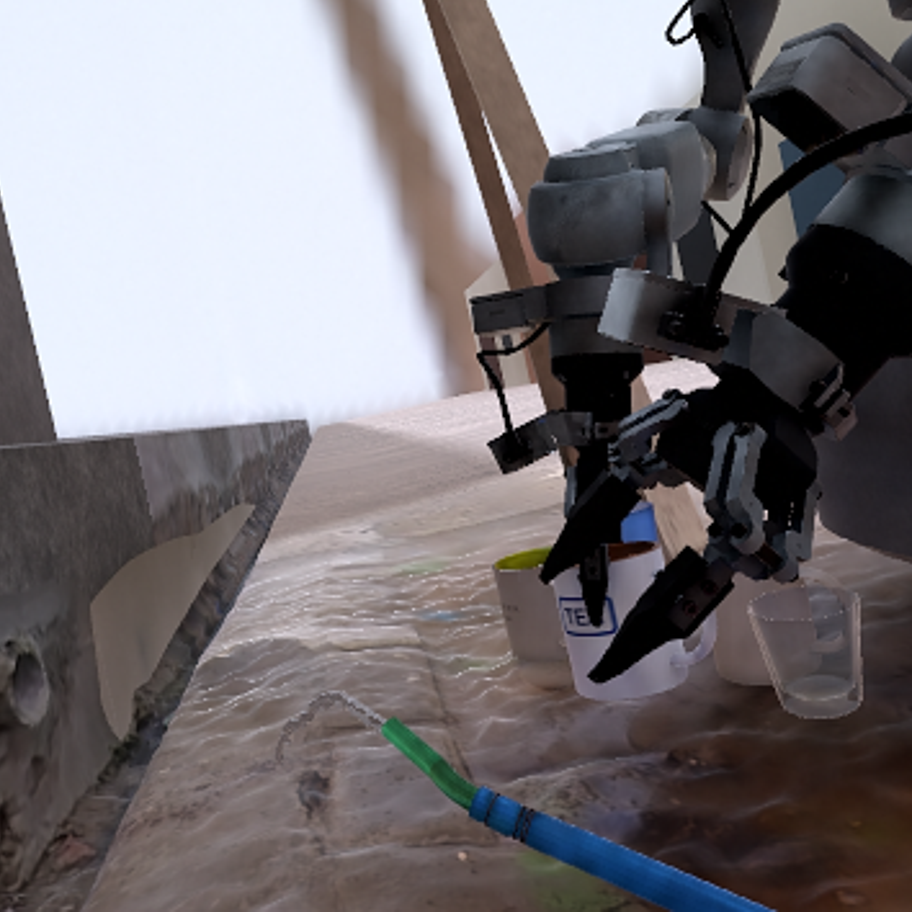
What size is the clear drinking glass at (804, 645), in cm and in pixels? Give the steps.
Real size ~ 9.9 cm
Edges: (803, 587), (807, 718)
Size in the image = sqrt((807 - 803)**2 + (718 - 587)**2) = 131 px
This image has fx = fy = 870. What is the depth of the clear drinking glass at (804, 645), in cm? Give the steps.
Distance = focal length * real size / size in the image = 870 * 9.9 / 131 = 65.7 cm
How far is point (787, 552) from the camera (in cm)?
30.0
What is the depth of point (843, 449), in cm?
71.7
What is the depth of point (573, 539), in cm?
41.9
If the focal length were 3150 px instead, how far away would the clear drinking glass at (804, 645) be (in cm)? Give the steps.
Distance = focal length * real size / size in the image = 3150 * 9.9 / 131 = 238.1 cm
